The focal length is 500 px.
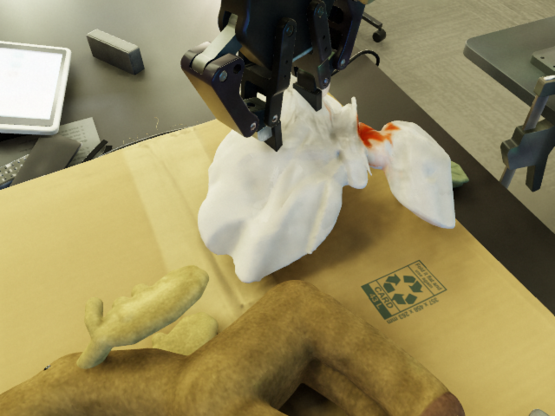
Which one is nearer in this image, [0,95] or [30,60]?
[0,95]

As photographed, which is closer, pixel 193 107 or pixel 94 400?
pixel 94 400

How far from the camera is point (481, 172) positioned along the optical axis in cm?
77.5

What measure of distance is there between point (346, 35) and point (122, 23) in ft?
3.091

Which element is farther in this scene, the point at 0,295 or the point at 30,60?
the point at 30,60

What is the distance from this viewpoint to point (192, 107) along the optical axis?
91.3 centimetres

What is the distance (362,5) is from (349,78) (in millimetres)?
650

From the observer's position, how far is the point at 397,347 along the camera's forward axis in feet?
0.842

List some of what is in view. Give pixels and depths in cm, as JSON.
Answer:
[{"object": "rectangular block", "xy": [108, 48], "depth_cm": 98.0}, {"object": "white plush toy", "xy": [256, 201], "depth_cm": 34.0}]

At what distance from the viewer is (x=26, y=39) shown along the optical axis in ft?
3.601

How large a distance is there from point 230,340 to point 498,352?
168mm

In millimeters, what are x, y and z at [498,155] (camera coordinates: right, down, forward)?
(821, -195, 1867)

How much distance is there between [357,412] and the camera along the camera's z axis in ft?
0.856

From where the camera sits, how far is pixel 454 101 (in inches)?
82.54

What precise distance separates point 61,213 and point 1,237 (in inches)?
1.78

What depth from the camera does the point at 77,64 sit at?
102.2 cm

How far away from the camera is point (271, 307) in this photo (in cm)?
27.3

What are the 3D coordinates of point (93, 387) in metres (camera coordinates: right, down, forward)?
(-0.091, 0.089, 0.249)
